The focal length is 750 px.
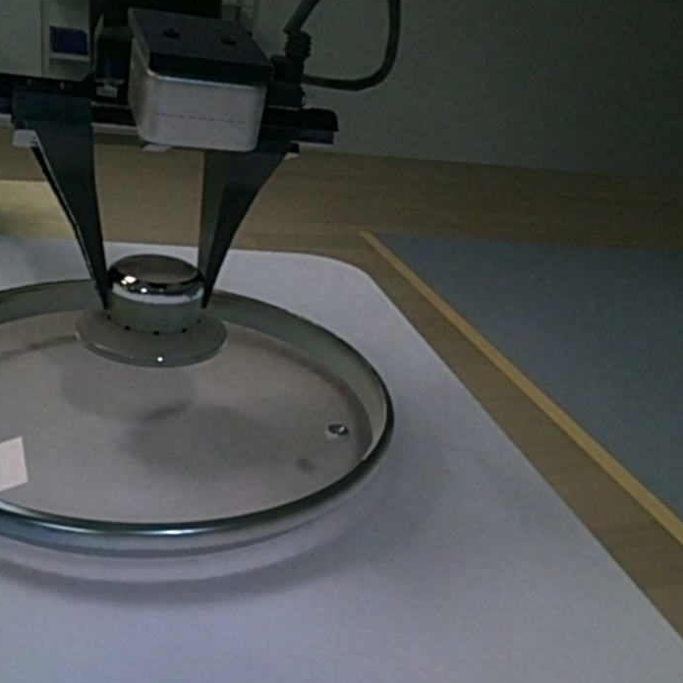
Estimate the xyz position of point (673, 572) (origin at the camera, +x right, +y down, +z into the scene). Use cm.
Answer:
(67.9, 47.4, 156.3)

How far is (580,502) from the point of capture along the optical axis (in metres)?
1.750

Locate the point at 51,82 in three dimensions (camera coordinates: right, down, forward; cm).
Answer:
(-12.2, -10.9, 31.4)

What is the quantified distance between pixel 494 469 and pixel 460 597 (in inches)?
4.05

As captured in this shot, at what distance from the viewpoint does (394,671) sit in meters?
0.252

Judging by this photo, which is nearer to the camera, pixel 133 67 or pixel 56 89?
pixel 133 67

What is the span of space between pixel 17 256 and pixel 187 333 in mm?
283

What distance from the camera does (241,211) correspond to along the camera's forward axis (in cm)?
34.3

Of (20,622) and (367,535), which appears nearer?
(20,622)

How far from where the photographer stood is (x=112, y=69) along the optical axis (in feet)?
0.976

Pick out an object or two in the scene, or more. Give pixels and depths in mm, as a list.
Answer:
- clear glass pot lid (120,464): 274 mm

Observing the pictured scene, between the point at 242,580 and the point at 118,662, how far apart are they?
5.7 centimetres

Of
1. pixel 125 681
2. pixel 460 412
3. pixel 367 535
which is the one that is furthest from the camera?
pixel 460 412

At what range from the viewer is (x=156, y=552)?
0.269 m

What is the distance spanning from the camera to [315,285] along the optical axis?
598 millimetres

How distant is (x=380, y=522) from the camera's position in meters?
0.327

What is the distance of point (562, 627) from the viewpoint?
28.5 cm

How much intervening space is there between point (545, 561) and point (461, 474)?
0.066 metres
